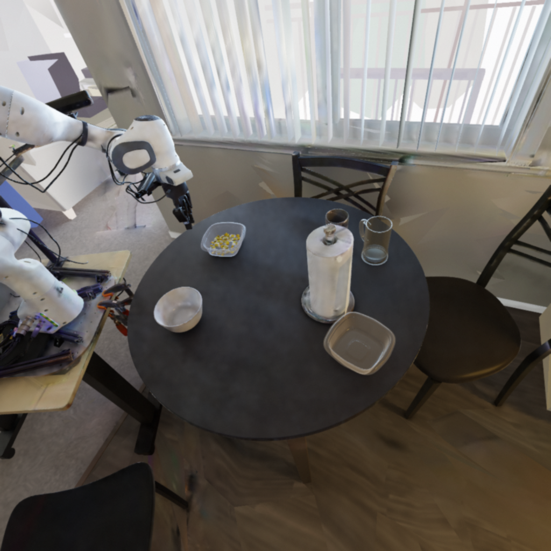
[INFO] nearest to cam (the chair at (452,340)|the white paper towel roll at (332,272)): The white paper towel roll
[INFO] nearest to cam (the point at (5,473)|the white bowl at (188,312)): The white bowl at (188,312)
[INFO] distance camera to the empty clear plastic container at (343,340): 98.4 centimetres
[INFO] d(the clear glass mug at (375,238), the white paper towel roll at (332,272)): 30.7 centimetres
